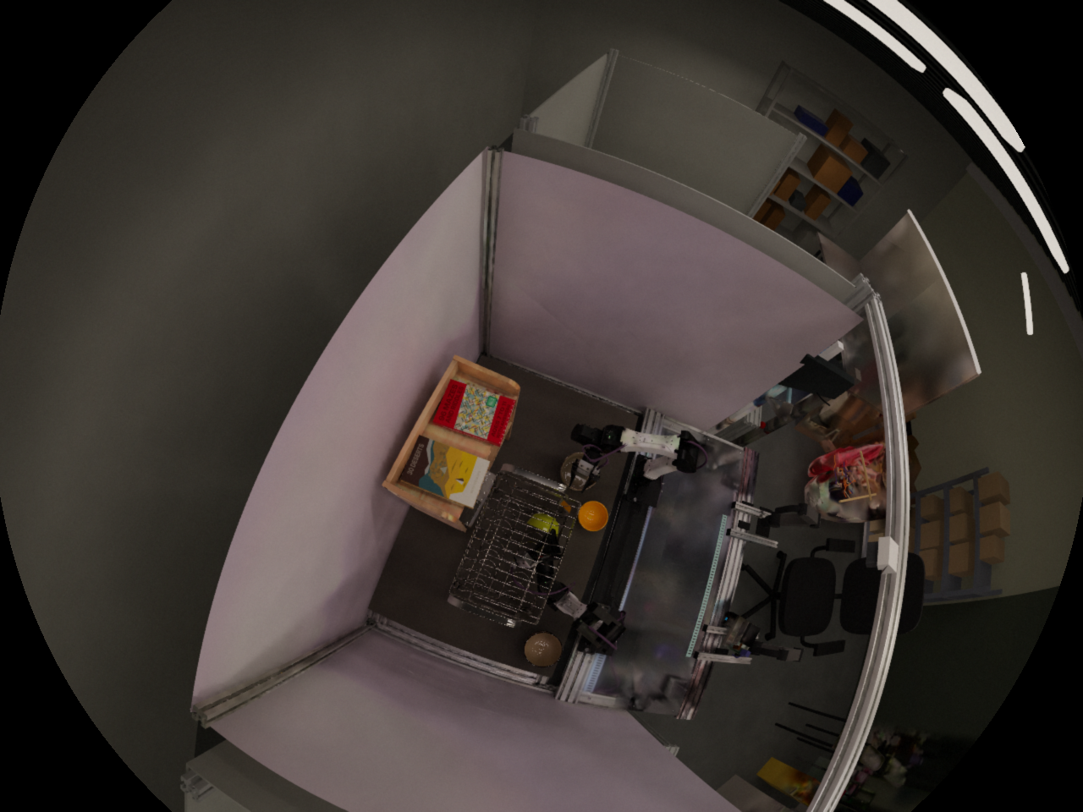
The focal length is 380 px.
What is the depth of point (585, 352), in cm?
139.9
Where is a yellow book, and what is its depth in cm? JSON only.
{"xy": [434, 478], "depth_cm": 90.9}
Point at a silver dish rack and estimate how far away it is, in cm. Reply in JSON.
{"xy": [484, 612], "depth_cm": 83.3}
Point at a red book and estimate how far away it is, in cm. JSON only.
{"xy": [477, 418], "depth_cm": 98.5}
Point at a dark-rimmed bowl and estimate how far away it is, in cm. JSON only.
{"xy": [550, 646], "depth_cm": 112.9}
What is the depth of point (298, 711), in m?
0.44
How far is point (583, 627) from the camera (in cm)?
87.7
